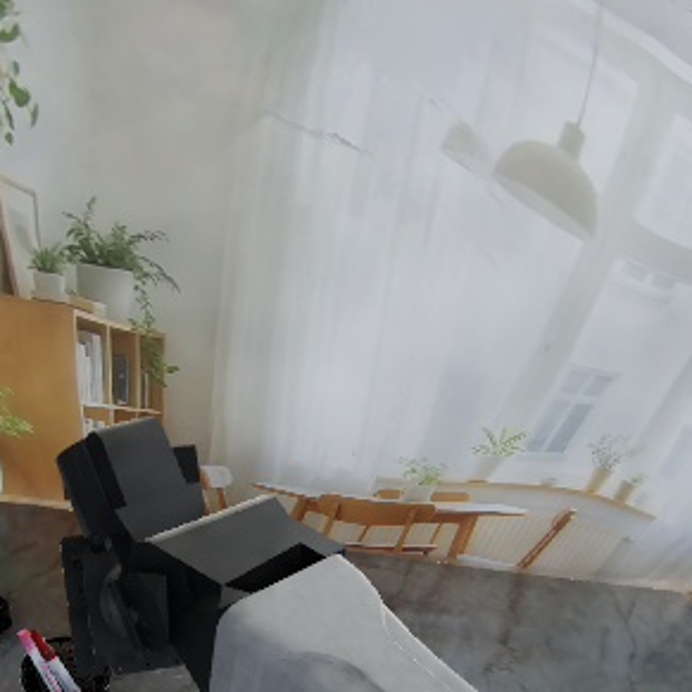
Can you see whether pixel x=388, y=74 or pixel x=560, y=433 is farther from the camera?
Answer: pixel x=560, y=433
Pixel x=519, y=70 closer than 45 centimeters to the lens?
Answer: No
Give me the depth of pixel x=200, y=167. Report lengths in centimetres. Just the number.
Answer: 57.0
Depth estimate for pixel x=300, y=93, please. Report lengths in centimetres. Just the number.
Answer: 56.2
